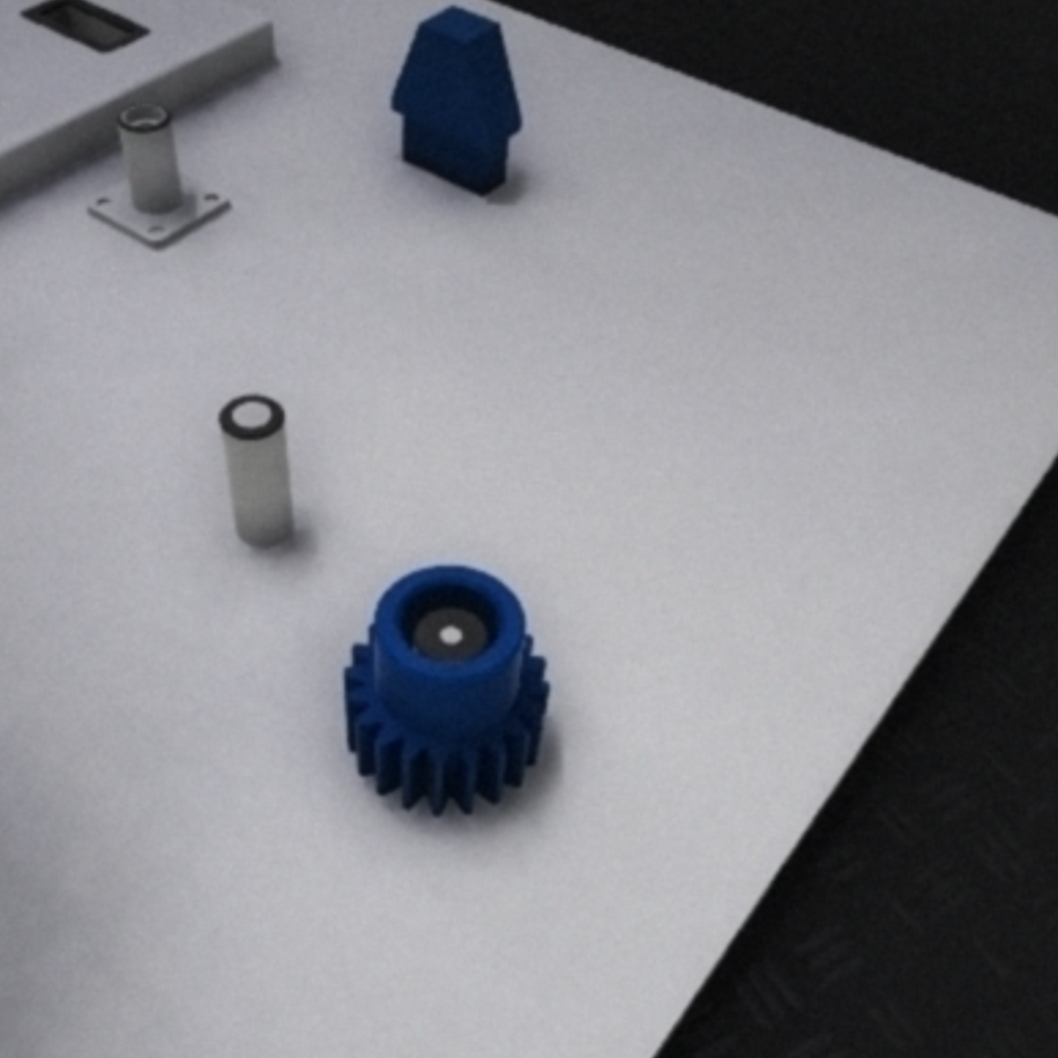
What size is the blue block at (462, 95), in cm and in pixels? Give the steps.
Physical span: about 2.7 cm
Endpoints: (436, 174), (488, 19)
Span in pixels = sqrt((488 - 436)^2 + (174 - 19)^2) = 163 px
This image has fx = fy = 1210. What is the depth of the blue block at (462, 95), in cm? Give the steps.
Distance from the camera = focal length * physical span / span in pixels = 1210 * 2.7 / 163 = 20.0 cm
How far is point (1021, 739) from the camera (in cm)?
14.8
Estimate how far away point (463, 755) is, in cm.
12.4
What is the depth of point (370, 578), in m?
0.153
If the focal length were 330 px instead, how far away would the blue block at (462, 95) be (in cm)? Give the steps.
Distance from the camera = focal length * physical span / span in pixels = 330 * 2.7 / 163 = 5.5 cm
